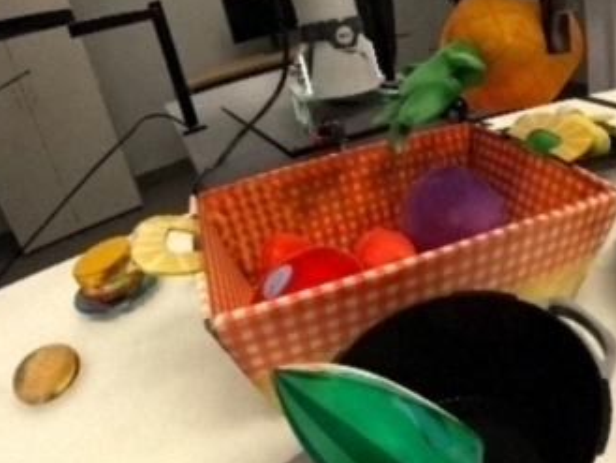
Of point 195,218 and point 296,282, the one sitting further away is point 195,218.
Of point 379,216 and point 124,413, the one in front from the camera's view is point 124,413.
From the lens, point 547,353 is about 7.0 inches away.
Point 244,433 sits 10.0 inches from the camera.
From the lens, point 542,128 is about 12.7 inches away.
